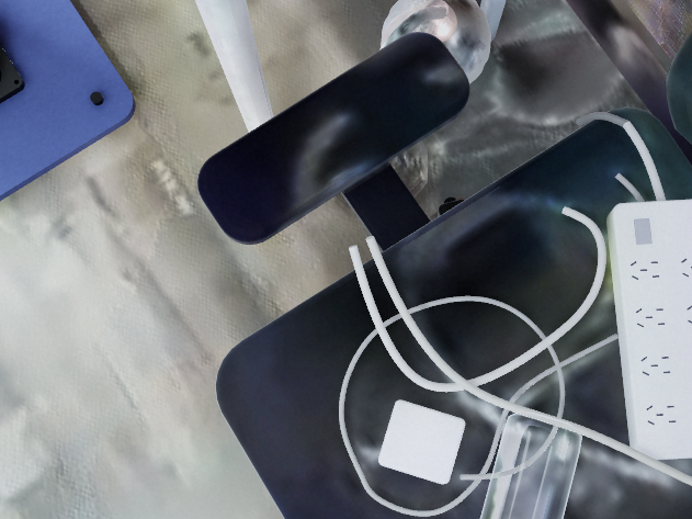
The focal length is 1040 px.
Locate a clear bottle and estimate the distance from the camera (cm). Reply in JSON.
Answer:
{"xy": [519, 505], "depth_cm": 80.9}

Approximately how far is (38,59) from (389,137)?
732 mm

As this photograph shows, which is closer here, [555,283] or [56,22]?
[555,283]

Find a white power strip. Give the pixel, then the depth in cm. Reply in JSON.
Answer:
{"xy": [678, 372], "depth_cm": 85.9}

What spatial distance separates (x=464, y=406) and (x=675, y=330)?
0.618 feet

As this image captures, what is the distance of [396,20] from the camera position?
1125mm

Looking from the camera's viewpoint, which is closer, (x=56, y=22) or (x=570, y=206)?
(x=570, y=206)

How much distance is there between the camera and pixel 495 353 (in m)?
0.895

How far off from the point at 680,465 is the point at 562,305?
167 mm

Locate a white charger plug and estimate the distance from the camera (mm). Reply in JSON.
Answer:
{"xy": [411, 446], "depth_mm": 854}

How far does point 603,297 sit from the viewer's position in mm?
903

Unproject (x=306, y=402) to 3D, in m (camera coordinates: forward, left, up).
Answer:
(0.891, 0.034, -0.122)

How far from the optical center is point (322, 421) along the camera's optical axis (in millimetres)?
887

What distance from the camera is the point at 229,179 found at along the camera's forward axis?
85.7 centimetres

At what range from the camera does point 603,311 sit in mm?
901

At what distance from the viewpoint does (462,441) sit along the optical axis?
0.880 meters

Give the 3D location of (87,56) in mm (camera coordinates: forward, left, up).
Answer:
(1415, 347, 272)

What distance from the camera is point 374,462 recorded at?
2.882 feet

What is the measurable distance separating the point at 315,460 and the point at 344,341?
104 mm
